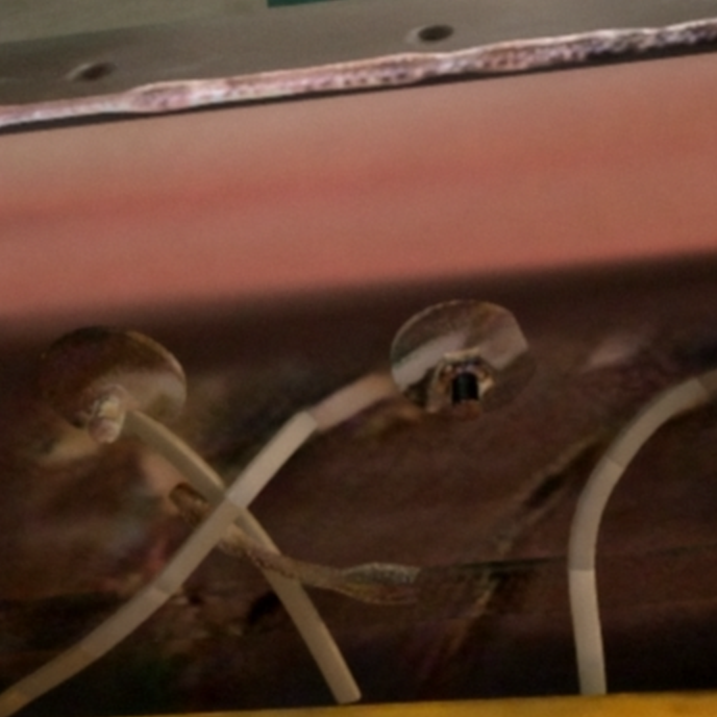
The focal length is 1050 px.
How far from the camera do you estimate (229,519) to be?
355 mm

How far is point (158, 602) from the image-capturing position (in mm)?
363

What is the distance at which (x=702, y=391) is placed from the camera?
34.0 cm

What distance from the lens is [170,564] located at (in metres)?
0.36

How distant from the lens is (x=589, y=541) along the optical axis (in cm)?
35.1

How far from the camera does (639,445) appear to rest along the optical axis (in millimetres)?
345

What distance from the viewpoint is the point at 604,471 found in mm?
345

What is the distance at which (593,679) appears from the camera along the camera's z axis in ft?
1.21
